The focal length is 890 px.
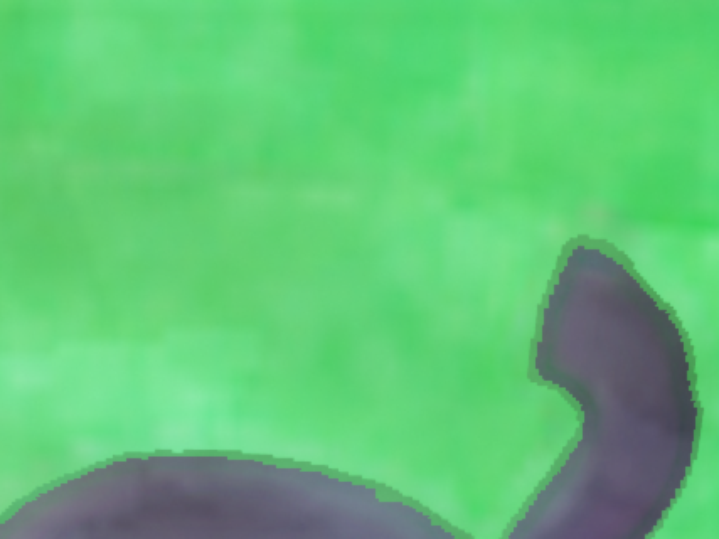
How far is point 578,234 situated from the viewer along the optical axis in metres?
0.049

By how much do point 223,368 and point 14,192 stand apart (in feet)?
0.048

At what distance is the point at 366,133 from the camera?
47 mm

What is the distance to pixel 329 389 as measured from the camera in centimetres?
5.1

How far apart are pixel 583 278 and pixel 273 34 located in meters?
0.021

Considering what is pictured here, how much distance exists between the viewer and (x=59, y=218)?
48mm

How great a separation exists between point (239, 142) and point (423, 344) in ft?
0.049

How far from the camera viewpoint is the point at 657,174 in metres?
0.048

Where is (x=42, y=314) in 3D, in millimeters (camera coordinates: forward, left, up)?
(49, 17, -2)

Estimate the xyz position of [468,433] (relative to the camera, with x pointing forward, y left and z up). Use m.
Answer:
(0.052, -0.006, -0.009)

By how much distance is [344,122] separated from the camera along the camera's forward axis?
47 mm

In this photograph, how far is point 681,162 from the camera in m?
0.048

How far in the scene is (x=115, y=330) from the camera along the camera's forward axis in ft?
0.162

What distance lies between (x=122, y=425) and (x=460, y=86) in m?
0.027

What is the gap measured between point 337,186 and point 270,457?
1.6 cm

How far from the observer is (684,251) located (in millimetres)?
49

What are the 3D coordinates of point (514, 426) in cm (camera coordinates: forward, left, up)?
(5.2, -0.9, -0.9)
